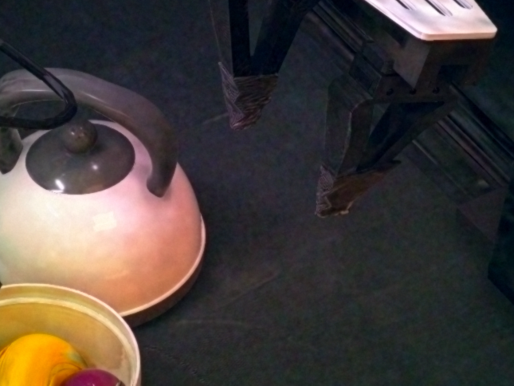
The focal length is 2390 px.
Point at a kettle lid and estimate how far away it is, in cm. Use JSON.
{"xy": [57, 165], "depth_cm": 123.3}
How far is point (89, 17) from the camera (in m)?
1.453
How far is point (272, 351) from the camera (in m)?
1.235
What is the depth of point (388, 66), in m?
0.950
